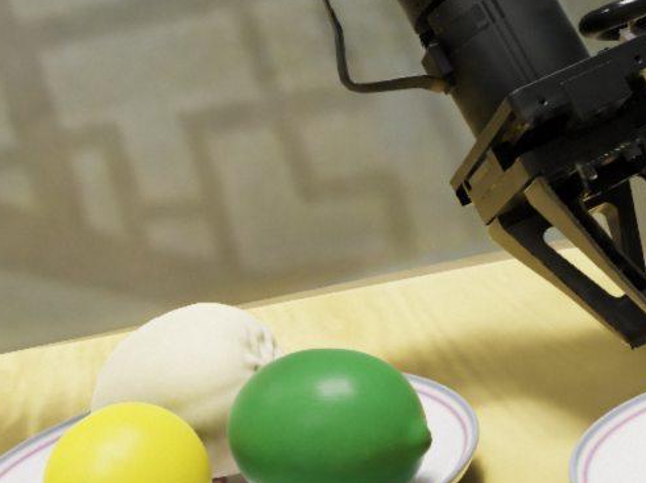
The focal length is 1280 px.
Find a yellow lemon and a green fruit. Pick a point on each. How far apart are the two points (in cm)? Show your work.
Yellow lemon: pixel (123, 452), depth ≈ 41.5 cm
Green fruit: pixel (313, 432), depth ≈ 42.1 cm
Gap across the image ≈ 6.2 cm
Depth gap = 42.1 - 41.5 = 0.6 cm
Total distance = sqrt(gap across the image^2 + depth gap^2) = sqrt(6.2^2 + 0.6^2) = 6.2 cm
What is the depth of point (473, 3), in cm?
50.0
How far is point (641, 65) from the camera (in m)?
0.478
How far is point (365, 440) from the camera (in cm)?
42.1
